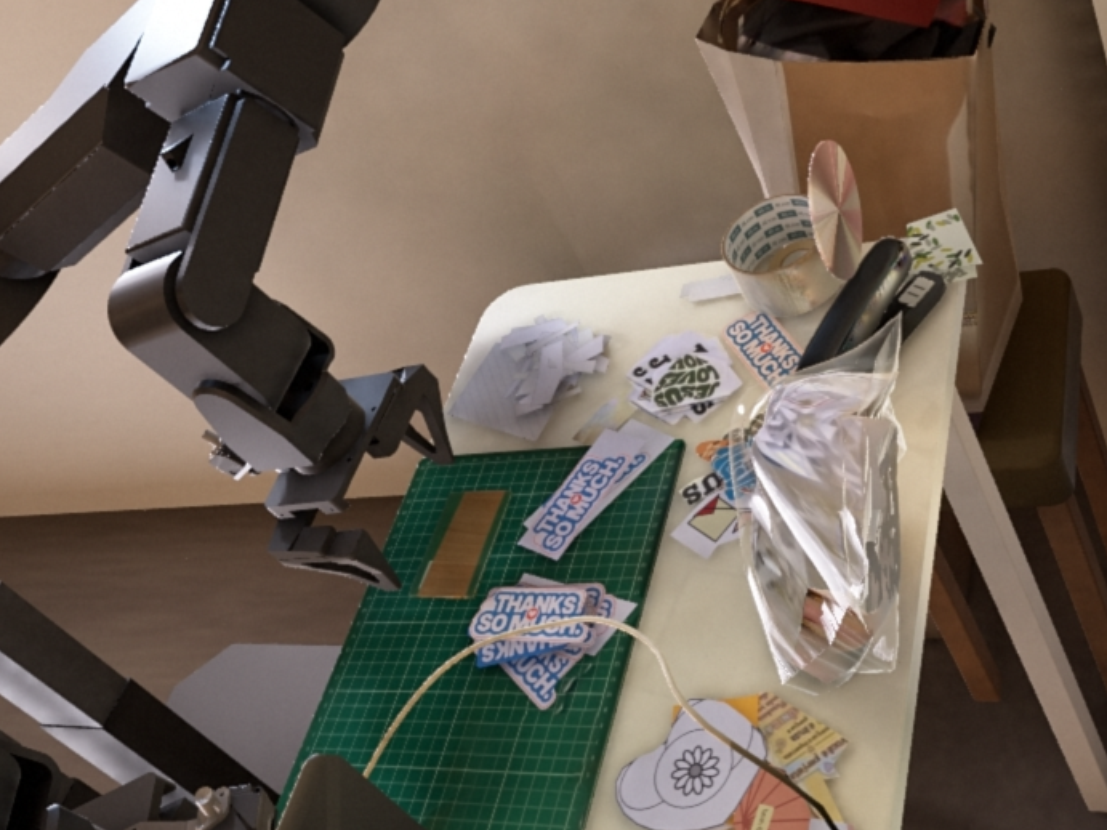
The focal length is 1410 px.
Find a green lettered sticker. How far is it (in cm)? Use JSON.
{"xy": [659, 393], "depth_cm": 100.4}
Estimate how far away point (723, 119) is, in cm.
146.5
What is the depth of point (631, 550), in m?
0.915
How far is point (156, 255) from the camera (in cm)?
84.8
